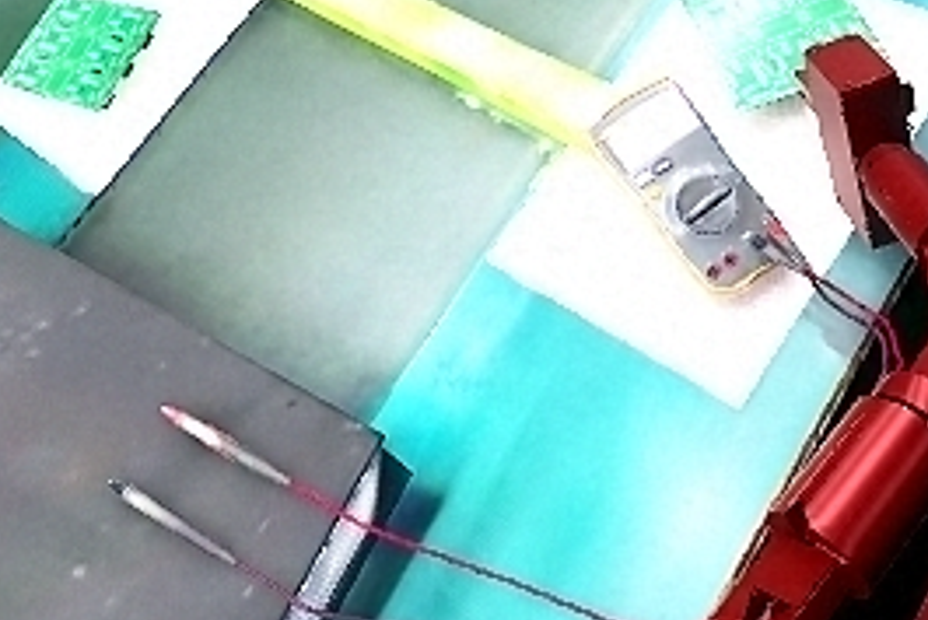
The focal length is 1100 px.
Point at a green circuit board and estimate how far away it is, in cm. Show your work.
Pixel: (737, 12)
Edges: (710, 55), (854, 0)
Apparent span = sqrt((854 - 710)**2 + (55 - 0)**2) = 154 px
Physical span ~ 13.2 cm
Depth = focal length * physical span / apparent span = 1100 * 13.2 / 154 = 94.3 cm
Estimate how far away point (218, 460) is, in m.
0.85
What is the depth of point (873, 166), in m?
0.77
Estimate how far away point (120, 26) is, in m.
1.19
